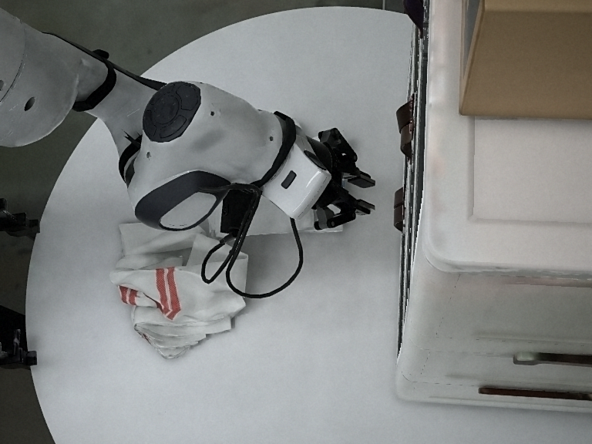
Which sits closer to the camera, the spot at pixel (x=264, y=6) or the spot at pixel (x=236, y=198), in this frame? Answer in a sentence.
In the comparison between the spot at pixel (x=264, y=6) and the spot at pixel (x=236, y=198), the closer to the camera is the spot at pixel (x=236, y=198).

Need to know the nearer one: the spot at pixel (x=571, y=22) or the spot at pixel (x=264, y=18). Answer in a sentence.
Of the spot at pixel (x=571, y=22) and the spot at pixel (x=264, y=18), nearest the camera position is the spot at pixel (x=571, y=22).

Which of the spot at pixel (x=489, y=129) and the spot at pixel (x=354, y=370) is at the front, depth-wise? Answer in a sentence.
Measured from the camera, the closer of the spot at pixel (x=489, y=129) and the spot at pixel (x=354, y=370) is the spot at pixel (x=489, y=129).

Distance, the spot at pixel (x=571, y=22) to the spot at pixel (x=489, y=129) (cm)? Answer in a sentence.
The distance of the spot at pixel (x=571, y=22) from the spot at pixel (x=489, y=129) is about 9.2 cm.

Distance of the spot at pixel (x=208, y=1) from the lens (cm)? Answer in a sentence.
In this image, the depth of the spot at pixel (x=208, y=1) is roughly 220.7 cm.

For the log: distance between the spot at pixel (x=208, y=1) and the spot at pixel (x=236, y=198) (cm)? Answer in a sentence.
The straight-line distance between the spot at pixel (x=208, y=1) and the spot at pixel (x=236, y=198) is 136.3 cm.

